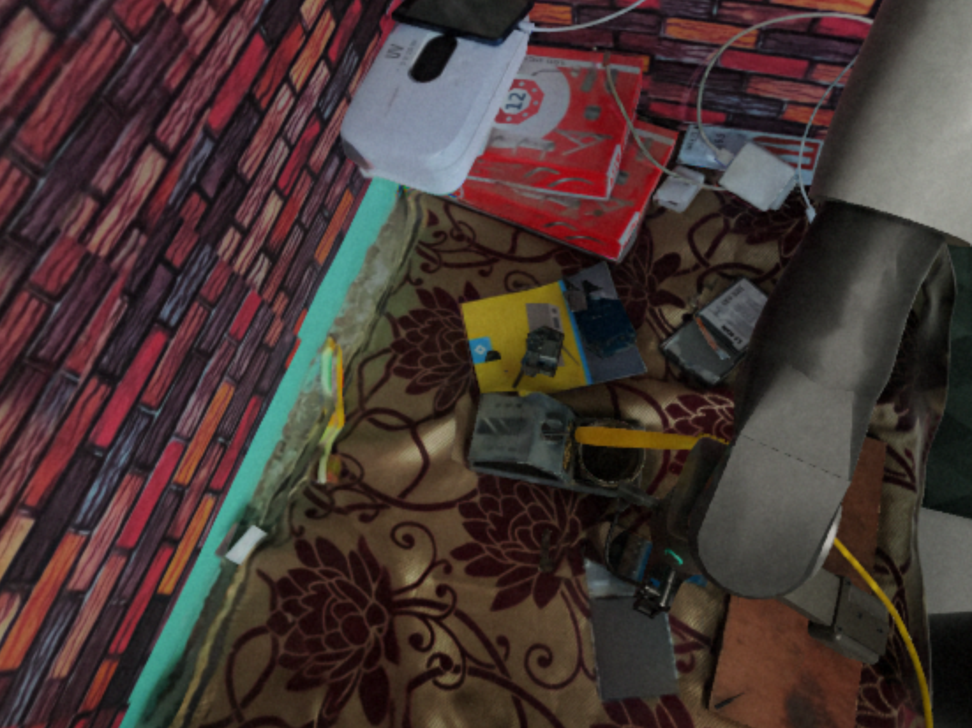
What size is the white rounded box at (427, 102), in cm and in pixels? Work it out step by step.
Physical size ≈ 17.1 cm
Edges: (390, 179), (459, 37)
Apparent size = √((459 - 390)² + (179 - 37)²) = 158 px
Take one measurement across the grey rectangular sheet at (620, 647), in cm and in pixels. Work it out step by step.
Physical size ≈ 7.2 cm
Edges: (592, 651), (671, 641)
Apparent size = √((671 - 592)² + (651 - 641)²) = 80 px
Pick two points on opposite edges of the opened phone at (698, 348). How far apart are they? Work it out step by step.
Physical size ≈ 6.5 cm
Edges: (677, 334), (730, 370)
Apparent size = √((730 - 677)² + (370 - 334)²) = 64 px
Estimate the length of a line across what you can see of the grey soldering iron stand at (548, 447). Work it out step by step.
Physical size ≈ 8.8 cm
Edges: (542, 484), (558, 400)
Apparent size = √((558 - 542)² + (484 - 400)²) = 86 px
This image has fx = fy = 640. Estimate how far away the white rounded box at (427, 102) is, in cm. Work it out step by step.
Depth = focal length × physical size / apparent size = 640 × 17.1 / 158 = 69.3 cm
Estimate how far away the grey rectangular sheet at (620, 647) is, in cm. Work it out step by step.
Depth = focal length × physical size / apparent size = 640 × 7.2 / 80 = 57.6 cm
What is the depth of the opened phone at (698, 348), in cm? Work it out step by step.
Depth = focal length × physical size / apparent size = 640 × 6.5 / 64 = 65.0 cm
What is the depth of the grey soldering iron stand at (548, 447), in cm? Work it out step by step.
Depth = focal length × physical size / apparent size = 640 × 8.8 / 86 = 65.5 cm
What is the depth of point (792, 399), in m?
0.311
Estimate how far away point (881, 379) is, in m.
0.311
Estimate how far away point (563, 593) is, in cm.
61.3
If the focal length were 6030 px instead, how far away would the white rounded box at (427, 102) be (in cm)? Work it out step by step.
Depth = focal length × physical size / apparent size = 6030 × 17.1 / 158 = 652.6 cm
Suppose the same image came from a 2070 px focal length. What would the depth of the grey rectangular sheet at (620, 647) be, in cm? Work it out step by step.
Depth = focal length × physical size / apparent size = 2070 × 7.2 / 80 = 186.3 cm
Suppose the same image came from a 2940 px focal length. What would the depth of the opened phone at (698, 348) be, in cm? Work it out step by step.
Depth = focal length × physical size / apparent size = 2940 × 6.5 / 64 = 298.6 cm
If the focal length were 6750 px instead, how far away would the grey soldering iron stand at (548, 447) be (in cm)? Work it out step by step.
Depth = focal length × physical size / apparent size = 6750 × 8.8 / 86 = 690.7 cm
